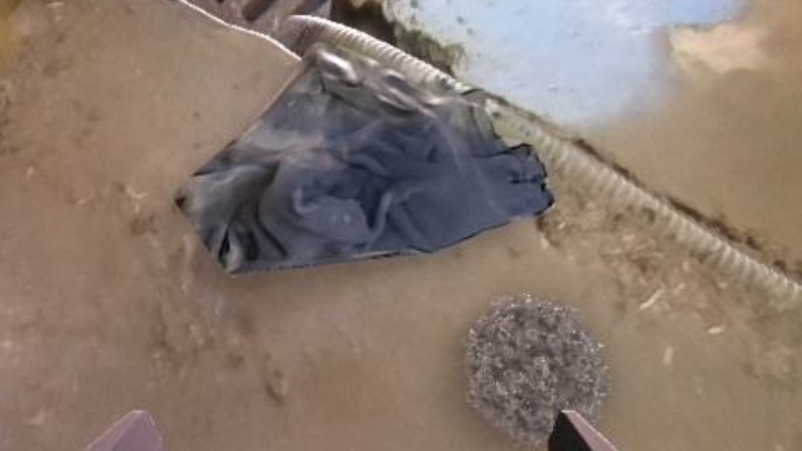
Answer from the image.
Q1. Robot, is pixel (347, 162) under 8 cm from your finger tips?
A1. No.

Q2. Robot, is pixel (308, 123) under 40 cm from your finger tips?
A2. Yes.

